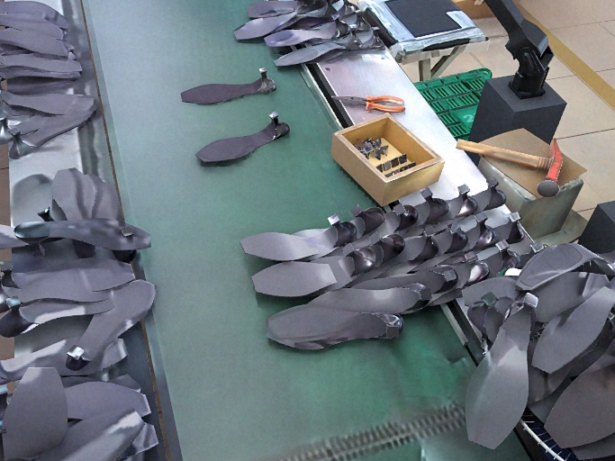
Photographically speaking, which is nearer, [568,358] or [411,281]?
[568,358]

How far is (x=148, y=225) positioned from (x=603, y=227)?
91.2 centimetres

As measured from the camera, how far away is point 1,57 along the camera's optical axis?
151.9 cm

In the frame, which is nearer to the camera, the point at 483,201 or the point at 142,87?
the point at 483,201

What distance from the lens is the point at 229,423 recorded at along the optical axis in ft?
3.350

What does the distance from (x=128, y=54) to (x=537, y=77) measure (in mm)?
1013

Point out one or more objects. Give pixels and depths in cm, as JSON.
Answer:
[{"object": "heeled sole", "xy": [215, 95], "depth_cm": 159.3}, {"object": "grey shoe sole", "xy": [265, 27], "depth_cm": 178.5}]

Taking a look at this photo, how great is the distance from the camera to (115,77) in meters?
1.632

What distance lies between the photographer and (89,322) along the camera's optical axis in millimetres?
1101

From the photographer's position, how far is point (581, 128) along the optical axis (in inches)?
115.99

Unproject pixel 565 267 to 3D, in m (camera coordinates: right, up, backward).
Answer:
(0.395, -0.057, -1.048)

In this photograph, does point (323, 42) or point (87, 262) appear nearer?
point (87, 262)

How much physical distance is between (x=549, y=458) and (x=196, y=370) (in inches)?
34.11

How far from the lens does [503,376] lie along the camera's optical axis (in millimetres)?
946

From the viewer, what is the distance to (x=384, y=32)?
7.203 ft

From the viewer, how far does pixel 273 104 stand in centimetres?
158.8

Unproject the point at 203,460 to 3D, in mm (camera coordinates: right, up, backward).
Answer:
(-155, -341, -978)

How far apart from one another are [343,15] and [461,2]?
152.6 cm
